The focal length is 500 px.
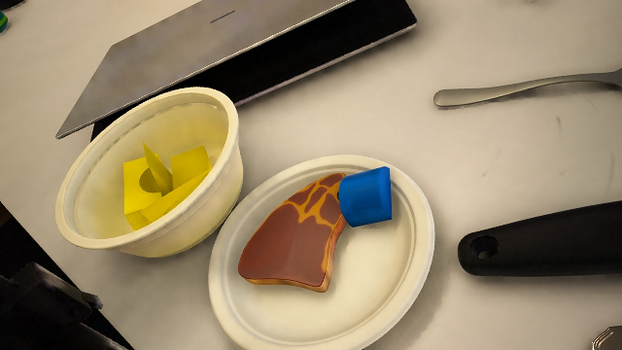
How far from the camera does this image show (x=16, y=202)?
0.521m

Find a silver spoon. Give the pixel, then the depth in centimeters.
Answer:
(469, 97), 36.0 centimeters

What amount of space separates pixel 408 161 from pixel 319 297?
114 mm

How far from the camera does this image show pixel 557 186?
11.50 inches

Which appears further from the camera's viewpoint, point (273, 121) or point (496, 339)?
point (273, 121)

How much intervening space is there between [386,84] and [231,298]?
212 millimetres

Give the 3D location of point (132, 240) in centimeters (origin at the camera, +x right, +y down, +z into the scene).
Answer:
(-11.3, 4.2, 31.6)

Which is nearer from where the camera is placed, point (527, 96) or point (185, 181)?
point (527, 96)

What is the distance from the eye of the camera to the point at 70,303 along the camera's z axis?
0.877 ft

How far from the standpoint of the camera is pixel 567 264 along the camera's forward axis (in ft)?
0.802

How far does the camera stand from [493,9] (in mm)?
418

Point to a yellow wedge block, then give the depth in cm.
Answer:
(164, 179), 38.3 cm

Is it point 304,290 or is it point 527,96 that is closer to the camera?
point 304,290

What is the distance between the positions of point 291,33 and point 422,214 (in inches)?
10.68

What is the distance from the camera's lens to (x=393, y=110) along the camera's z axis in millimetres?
388

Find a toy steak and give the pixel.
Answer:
(308, 260)

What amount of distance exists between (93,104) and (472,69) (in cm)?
35.0

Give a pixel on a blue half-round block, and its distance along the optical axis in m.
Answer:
(368, 192), 0.310 m

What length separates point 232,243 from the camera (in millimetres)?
346

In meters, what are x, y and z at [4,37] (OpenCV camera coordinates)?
(-0.562, -0.252, 0.913)

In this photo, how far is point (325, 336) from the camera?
277 mm
